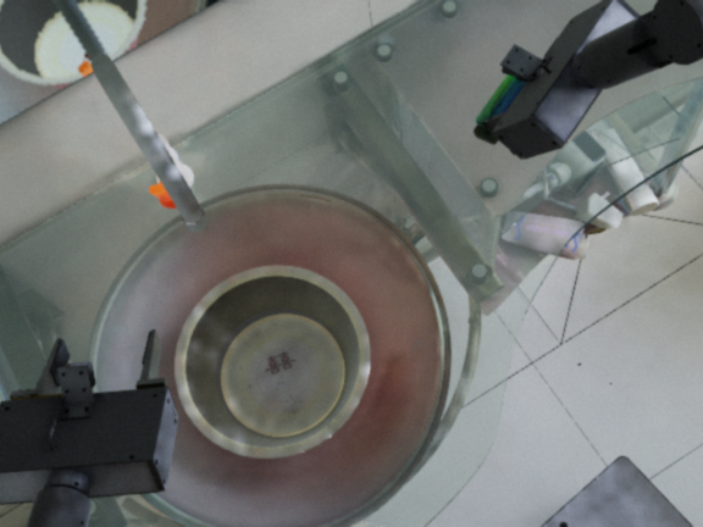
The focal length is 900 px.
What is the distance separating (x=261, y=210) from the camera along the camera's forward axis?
108.7cm

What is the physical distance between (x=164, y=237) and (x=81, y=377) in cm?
30.7

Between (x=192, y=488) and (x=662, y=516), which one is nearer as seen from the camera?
(x=192, y=488)

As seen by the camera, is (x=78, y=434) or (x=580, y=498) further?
(x=580, y=498)

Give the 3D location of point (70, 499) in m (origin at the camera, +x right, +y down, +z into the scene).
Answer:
(-0.227, 0.190, 0.719)

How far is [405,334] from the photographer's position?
1.049m

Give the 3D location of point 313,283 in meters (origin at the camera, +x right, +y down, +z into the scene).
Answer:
(-0.045, 0.024, 1.057)

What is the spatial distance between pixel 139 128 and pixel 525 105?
0.366 m

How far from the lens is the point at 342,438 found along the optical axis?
3.454 feet

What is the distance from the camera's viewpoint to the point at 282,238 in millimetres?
1108

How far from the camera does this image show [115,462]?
0.741m

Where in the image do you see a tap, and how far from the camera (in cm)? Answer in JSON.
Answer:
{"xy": [177, 179], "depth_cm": 77.4}

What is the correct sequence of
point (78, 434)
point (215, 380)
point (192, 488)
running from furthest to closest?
point (215, 380)
point (192, 488)
point (78, 434)

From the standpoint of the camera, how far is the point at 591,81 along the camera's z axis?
81.8 centimetres

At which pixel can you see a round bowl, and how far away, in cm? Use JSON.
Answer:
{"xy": [198, 354], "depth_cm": 106.6}

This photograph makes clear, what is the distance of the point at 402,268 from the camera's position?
1.043 metres

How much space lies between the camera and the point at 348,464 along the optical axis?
102.0 centimetres

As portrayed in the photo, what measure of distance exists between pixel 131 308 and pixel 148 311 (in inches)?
0.95

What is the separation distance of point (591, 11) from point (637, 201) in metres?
0.586
